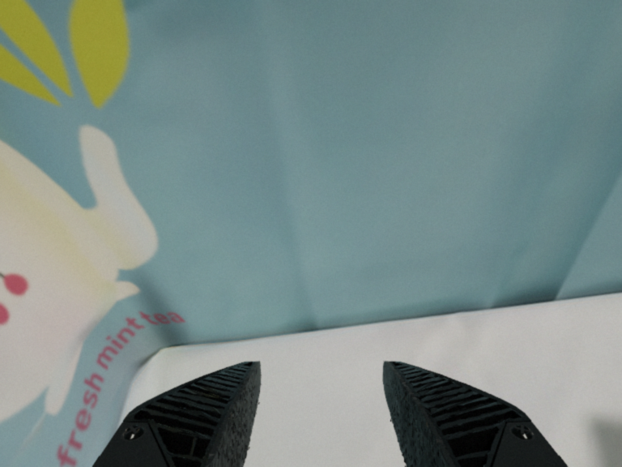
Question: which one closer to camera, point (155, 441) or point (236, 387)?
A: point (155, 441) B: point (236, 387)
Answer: A

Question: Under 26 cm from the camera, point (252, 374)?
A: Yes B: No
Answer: A

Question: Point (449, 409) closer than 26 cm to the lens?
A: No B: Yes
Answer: B

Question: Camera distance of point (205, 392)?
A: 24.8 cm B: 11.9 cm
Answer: B

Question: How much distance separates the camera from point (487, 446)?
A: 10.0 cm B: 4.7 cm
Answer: A

